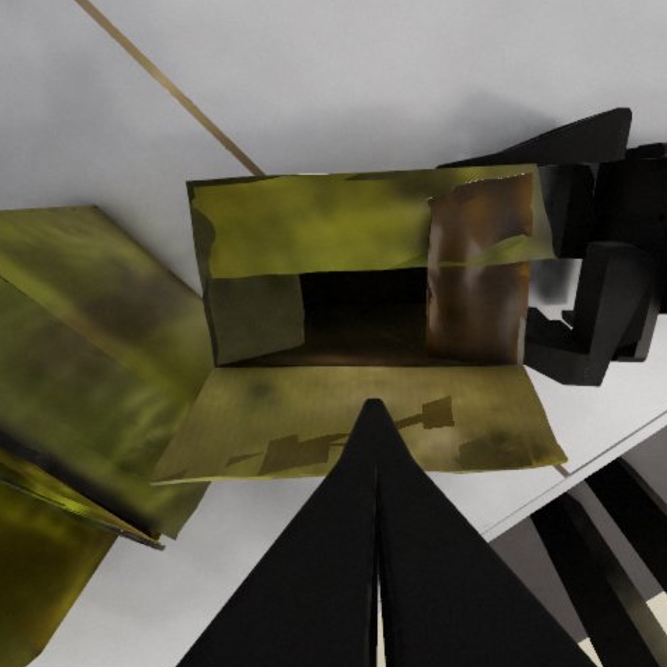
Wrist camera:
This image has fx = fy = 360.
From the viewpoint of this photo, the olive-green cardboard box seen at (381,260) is 13.8cm away.
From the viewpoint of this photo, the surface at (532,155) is 14.5cm away.
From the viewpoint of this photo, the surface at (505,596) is 4.4cm away.
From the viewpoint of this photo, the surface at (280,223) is 13.6cm away.
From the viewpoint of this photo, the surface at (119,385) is 17.4cm away.
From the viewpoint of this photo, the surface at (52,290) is 17.1cm away.
